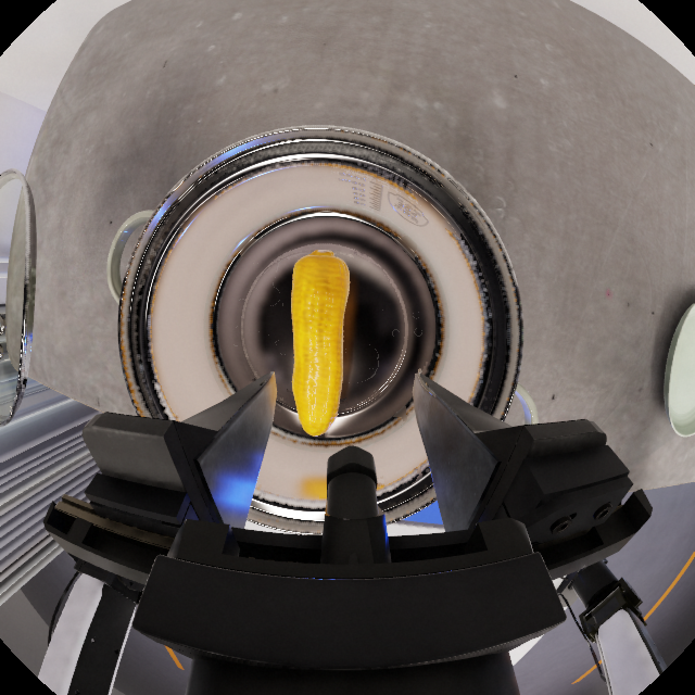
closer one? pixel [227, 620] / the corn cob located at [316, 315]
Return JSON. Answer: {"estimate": "pixel [227, 620]"}
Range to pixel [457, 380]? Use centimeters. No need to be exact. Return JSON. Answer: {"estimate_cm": 19}
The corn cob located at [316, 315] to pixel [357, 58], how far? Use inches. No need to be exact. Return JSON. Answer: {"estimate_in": 12}
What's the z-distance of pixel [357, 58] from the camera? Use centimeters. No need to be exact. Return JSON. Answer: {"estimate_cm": 24}
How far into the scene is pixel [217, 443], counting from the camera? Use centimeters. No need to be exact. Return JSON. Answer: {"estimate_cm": 8}
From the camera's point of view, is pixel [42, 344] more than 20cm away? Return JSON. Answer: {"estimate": true}
